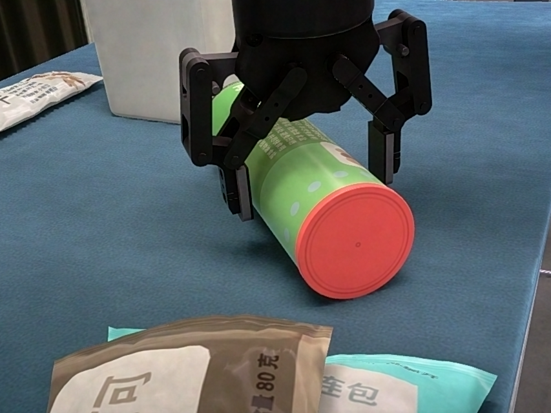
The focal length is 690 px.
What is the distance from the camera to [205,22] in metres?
0.578

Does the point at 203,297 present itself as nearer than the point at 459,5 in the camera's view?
Yes

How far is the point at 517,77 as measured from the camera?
0.680 metres

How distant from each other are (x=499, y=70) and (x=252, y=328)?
1.738 ft

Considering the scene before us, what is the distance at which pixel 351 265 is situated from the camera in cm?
36.5

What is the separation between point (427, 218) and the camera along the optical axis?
446mm

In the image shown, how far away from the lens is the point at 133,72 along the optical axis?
0.625m

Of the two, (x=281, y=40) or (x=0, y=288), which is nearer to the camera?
(x=281, y=40)

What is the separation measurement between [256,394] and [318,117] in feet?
1.391

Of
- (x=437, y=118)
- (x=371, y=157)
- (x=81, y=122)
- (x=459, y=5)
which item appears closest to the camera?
(x=371, y=157)

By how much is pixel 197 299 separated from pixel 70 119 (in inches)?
13.72

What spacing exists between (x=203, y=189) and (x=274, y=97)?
158 mm

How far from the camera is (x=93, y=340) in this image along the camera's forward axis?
0.361 meters

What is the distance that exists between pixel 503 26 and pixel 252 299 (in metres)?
0.621

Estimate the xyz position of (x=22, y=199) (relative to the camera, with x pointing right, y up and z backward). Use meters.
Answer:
(-0.188, 0.006, -0.518)

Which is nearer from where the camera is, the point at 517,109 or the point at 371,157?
the point at 371,157

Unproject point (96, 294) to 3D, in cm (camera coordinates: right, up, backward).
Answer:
(-10.3, -5.1, -39.8)

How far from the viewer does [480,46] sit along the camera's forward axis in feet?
2.569

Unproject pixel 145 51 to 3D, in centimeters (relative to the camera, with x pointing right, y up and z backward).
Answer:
(-11.4, 13.6, -60.7)

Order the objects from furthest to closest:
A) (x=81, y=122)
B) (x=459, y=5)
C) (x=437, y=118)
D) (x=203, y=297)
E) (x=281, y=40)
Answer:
1. (x=459, y=5)
2. (x=81, y=122)
3. (x=437, y=118)
4. (x=203, y=297)
5. (x=281, y=40)

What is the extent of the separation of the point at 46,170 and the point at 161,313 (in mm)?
239

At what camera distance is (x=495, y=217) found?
1.447 feet

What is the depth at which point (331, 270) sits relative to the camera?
362 millimetres
